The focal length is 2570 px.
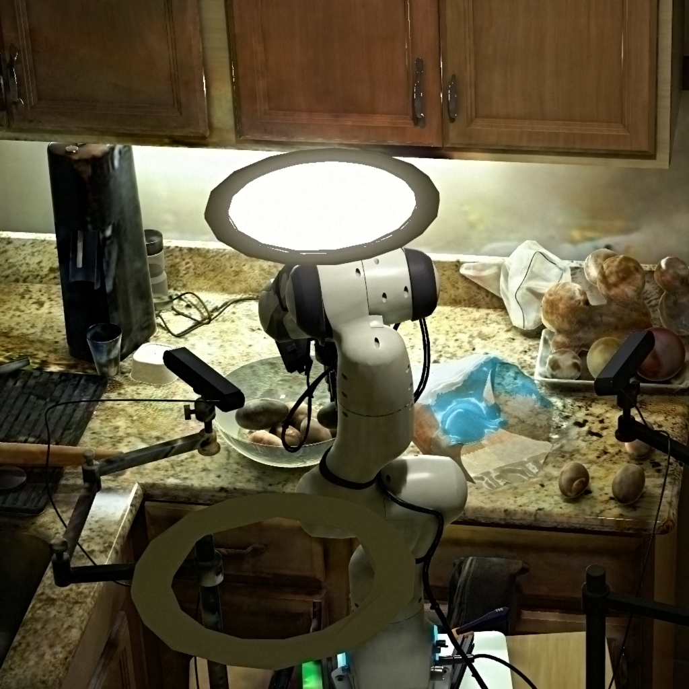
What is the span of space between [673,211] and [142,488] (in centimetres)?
109.5

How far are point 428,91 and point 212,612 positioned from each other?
97.5cm

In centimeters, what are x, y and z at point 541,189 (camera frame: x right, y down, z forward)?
(35.9, -28.3, 470.1)

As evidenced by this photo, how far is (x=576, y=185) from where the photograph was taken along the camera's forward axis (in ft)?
15.364

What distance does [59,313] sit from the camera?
4894mm

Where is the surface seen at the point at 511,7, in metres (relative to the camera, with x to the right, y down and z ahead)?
(0.269, -0.545, 4.164)

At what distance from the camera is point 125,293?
469.5 centimetres

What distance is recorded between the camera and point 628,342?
402.2cm

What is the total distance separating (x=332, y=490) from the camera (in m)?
3.730

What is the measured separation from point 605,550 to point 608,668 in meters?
0.327

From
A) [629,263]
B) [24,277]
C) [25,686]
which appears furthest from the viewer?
[24,277]

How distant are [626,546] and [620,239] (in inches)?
26.73

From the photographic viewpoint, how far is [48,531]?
4.308m

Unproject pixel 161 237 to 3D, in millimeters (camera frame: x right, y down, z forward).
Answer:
(-344, -200, 4832)

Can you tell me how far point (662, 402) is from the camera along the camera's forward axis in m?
4.536

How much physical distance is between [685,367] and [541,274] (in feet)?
1.034

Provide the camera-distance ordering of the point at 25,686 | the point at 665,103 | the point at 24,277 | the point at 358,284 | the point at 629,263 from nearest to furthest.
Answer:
the point at 358,284 < the point at 25,686 < the point at 665,103 < the point at 629,263 < the point at 24,277

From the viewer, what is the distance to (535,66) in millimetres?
4212

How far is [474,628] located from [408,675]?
0.884ft

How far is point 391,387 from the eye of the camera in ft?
11.868

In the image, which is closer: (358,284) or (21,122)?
(358,284)

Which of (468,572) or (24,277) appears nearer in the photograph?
(468,572)

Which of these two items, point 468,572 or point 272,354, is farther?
point 272,354
